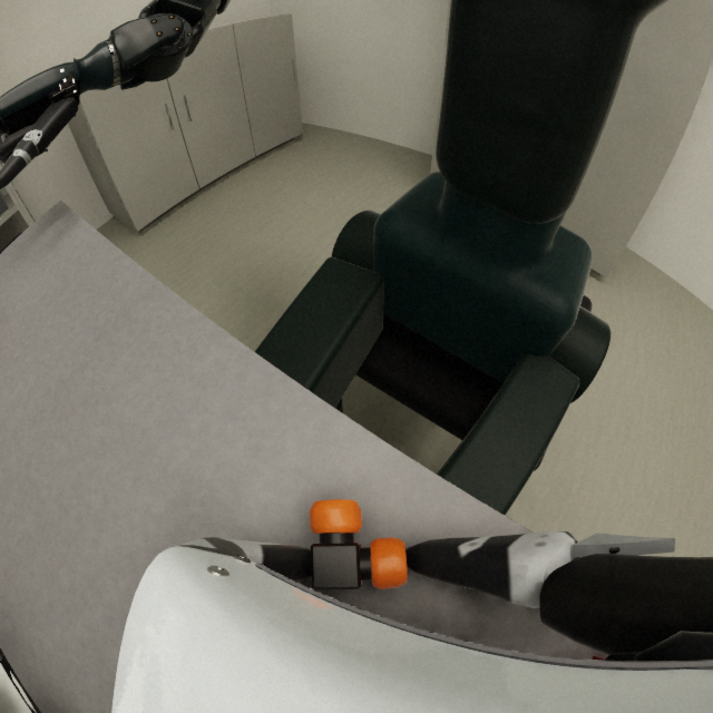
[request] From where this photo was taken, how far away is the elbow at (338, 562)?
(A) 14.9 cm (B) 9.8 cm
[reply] B
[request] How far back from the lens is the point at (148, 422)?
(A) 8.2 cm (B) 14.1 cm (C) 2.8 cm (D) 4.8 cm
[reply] B
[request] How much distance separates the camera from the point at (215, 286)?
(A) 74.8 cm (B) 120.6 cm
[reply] B
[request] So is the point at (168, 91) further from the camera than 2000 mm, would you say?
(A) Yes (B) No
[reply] B
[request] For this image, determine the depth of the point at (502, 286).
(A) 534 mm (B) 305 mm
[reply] B
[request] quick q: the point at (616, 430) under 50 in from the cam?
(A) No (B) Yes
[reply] B
